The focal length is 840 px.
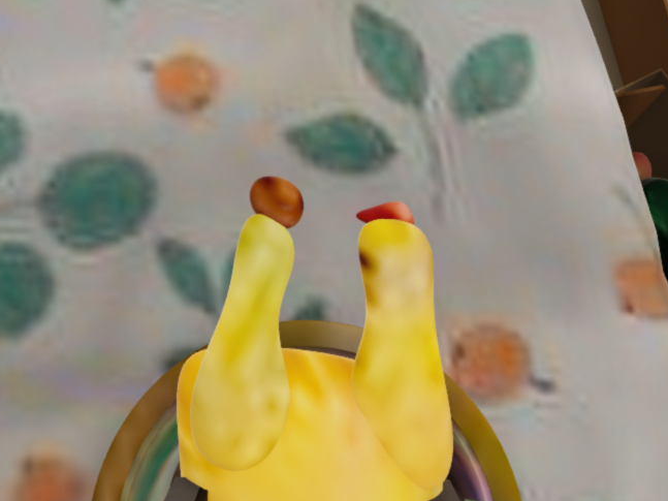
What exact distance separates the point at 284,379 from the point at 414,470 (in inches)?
1.01

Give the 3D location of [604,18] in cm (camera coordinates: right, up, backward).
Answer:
(27.7, 23.9, -88.4)

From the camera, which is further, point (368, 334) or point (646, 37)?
point (646, 37)

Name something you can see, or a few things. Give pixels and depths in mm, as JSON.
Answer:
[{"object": "yellow rubber chicken", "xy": [312, 481], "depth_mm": 133}]

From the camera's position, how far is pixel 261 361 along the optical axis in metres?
0.140

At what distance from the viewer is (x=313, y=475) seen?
0.438ft

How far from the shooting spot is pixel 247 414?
13.7 cm

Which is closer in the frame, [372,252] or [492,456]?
[372,252]

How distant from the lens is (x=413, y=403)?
0.138m

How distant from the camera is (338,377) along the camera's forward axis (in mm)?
147

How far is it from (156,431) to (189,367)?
0.120 ft

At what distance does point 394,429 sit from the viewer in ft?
0.451

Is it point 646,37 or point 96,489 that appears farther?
point 646,37

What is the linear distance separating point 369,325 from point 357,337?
0.137 feet

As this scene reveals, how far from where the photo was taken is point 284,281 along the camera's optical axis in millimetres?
144

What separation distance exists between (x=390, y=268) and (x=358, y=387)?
0.83 inches

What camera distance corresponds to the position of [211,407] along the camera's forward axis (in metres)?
0.139

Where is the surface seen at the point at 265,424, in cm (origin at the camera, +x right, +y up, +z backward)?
(-1.1, -2.8, -13.7)
